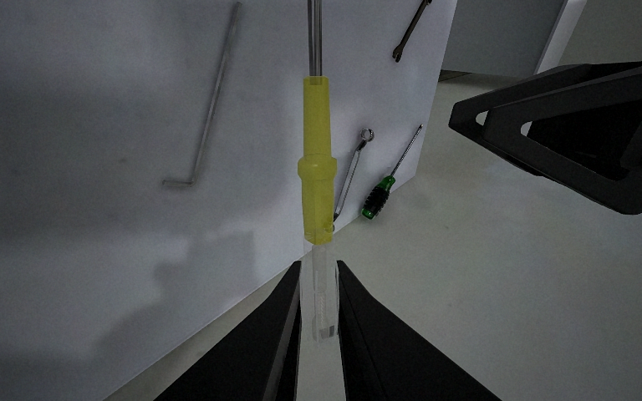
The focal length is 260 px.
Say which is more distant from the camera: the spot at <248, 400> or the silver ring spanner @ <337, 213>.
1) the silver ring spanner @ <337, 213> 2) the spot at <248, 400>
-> 1
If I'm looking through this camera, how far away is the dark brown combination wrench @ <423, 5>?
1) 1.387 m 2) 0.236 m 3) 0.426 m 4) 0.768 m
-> 3
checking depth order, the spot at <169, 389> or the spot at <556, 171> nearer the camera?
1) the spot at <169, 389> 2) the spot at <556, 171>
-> 1
